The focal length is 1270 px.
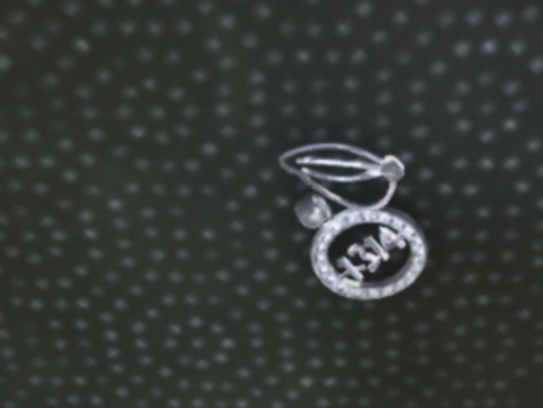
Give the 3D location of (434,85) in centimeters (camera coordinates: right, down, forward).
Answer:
(1.7, -1.2, 12.9)

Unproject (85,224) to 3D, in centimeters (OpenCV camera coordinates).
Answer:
(-2.1, 0.2, 14.5)

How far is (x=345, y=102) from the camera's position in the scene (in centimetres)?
13.1

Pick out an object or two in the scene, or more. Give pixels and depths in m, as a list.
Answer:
- jewellery (308, 205): 0.137 m

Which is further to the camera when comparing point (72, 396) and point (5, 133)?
point (72, 396)

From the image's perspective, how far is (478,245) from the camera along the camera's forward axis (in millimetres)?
142

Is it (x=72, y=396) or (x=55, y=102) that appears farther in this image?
(x=72, y=396)

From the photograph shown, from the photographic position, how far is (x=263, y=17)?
0.412 feet

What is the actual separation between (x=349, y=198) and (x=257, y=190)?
0.034 feet

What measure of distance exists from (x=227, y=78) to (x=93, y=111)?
15 millimetres

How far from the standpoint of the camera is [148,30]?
128mm

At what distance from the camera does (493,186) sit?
0.450 ft

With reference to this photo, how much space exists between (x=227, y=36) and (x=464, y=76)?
0.02 metres

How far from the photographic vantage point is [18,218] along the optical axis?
145mm

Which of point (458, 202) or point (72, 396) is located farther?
point (72, 396)

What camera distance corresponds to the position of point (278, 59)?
12.9cm

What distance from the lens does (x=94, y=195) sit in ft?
0.47

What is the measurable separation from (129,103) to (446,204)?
0.119 ft
